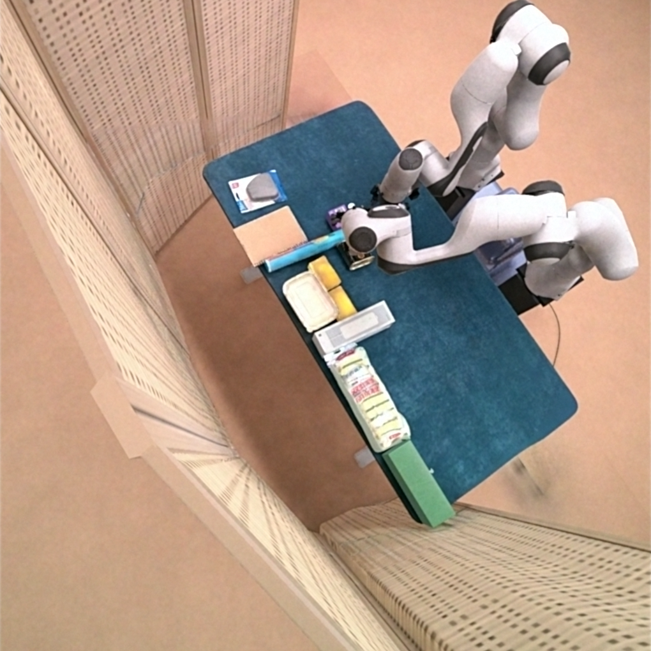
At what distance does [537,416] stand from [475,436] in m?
0.236

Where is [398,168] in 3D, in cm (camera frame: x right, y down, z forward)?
(20.9, -45.0, 134.1)

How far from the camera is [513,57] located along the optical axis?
1.125 meters

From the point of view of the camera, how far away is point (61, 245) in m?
0.421

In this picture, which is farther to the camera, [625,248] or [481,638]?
[625,248]

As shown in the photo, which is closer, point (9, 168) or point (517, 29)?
point (9, 168)

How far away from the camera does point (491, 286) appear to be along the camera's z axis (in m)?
1.693

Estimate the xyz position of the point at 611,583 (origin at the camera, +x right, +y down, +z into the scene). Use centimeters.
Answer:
(47.0, 42.3, 77.0)

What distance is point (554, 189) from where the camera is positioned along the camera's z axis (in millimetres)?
1182

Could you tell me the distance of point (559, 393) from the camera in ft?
5.322

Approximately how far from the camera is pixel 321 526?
2.002 meters

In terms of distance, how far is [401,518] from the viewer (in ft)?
5.463

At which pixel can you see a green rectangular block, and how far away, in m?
(429, 499), 1.373 m

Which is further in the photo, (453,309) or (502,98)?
(453,309)

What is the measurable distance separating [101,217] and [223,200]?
643mm

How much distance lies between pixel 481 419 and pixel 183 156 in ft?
5.044

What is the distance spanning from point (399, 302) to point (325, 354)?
341 millimetres

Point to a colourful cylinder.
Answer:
[318,246]

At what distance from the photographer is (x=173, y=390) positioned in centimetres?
74.7
